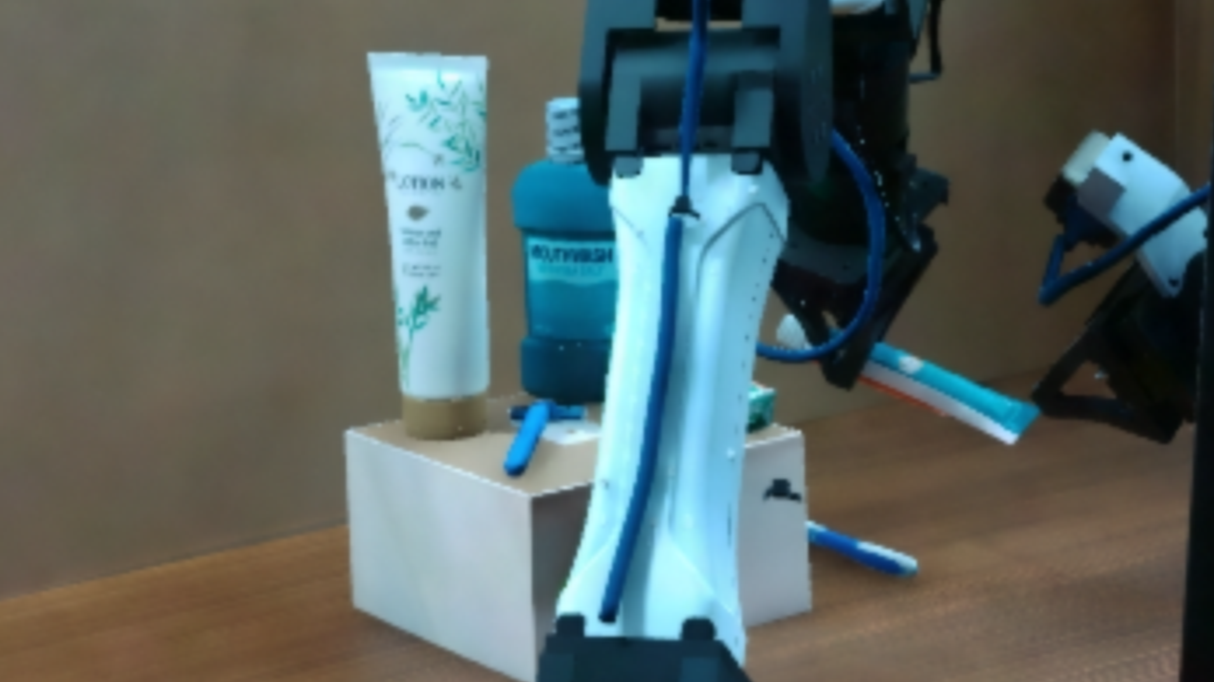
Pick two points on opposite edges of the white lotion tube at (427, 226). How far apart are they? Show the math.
Physical size ≈ 18.6 cm
Edge pixels: (426, 56), (430, 398)
Size in the image = √((430 - 426)² + (398 - 56)²) = 342 px
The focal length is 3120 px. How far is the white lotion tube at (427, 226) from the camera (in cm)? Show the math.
Distance from the camera = focal length × physical size / size in the image = 3120 × 18.6 / 342 = 169.7 cm
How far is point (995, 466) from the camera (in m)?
2.002
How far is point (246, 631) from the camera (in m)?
1.726
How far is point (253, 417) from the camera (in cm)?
187.7
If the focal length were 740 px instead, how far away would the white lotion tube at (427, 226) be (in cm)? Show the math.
Distance from the camera = focal length × physical size / size in the image = 740 × 18.6 / 342 = 40.2 cm
